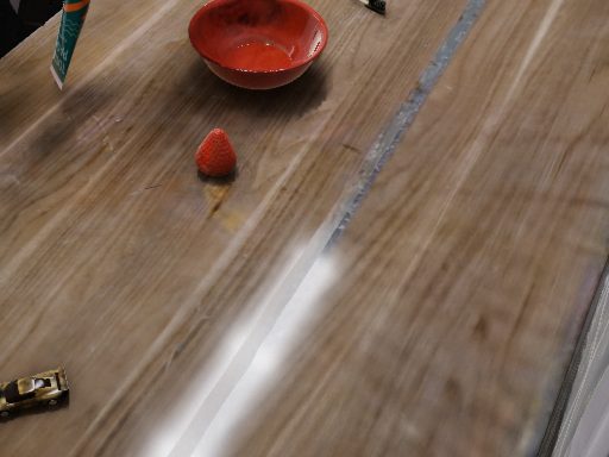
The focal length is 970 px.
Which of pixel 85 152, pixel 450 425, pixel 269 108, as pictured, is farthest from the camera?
pixel 269 108

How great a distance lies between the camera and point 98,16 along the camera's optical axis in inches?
48.75

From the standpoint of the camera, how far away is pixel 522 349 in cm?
90.1

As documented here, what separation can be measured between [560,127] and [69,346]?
0.615 metres

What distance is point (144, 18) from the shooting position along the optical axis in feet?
4.069

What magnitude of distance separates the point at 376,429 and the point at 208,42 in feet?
1.809

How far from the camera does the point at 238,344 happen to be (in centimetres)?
88.7

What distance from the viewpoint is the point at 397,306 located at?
0.929 m

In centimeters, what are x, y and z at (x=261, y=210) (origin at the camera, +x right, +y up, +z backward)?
(-4.5, 1.9, -101.0)

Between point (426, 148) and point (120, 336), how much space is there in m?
0.415

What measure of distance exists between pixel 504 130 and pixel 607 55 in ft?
0.728

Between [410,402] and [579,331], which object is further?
[579,331]

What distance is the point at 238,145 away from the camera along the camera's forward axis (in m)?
1.078

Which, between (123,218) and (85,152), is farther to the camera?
(85,152)

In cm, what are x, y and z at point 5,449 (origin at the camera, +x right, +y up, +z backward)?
(-24.7, -18.2, -79.9)

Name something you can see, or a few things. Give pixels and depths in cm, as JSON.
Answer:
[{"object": "red fruit", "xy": [219, 157], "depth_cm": 101.9}, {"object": "red bowl", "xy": [268, 41], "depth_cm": 120.4}]

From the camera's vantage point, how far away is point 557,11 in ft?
4.279

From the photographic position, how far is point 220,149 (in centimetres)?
101.6
